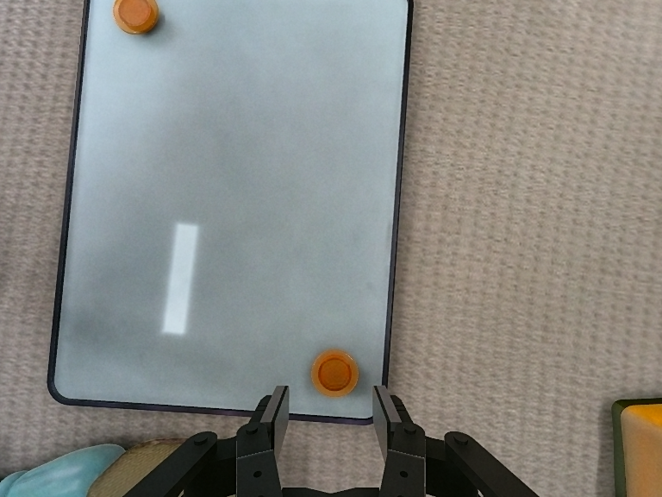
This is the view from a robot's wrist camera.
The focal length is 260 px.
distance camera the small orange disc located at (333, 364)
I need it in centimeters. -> 17 cm
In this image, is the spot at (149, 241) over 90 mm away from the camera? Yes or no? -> yes
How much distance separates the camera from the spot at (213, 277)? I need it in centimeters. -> 18 cm
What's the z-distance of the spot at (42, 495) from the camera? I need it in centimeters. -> 15 cm
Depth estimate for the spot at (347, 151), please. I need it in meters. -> 0.18 m
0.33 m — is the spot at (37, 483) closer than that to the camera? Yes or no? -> yes
